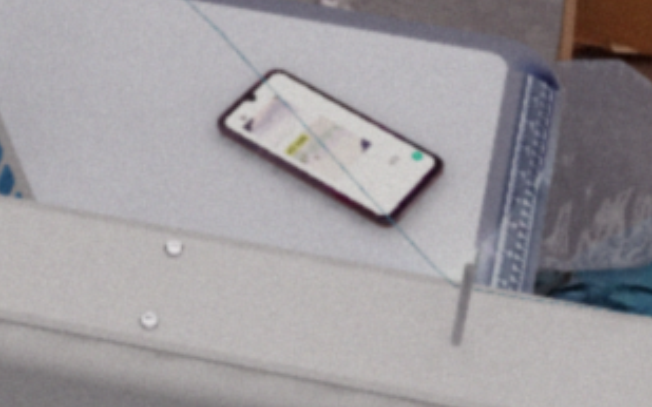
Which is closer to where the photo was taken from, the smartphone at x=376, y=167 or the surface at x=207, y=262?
The surface at x=207, y=262
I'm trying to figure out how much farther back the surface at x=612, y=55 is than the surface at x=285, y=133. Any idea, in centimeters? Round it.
~55 cm
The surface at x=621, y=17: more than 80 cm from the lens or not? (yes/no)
Yes
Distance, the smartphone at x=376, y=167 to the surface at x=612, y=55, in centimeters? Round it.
~65 cm
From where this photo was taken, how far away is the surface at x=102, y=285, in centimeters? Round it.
~56 cm
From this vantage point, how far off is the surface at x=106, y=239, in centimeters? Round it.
~57 cm
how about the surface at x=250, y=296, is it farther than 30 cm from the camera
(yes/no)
Yes
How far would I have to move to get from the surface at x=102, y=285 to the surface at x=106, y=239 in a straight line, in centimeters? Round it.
~2 cm
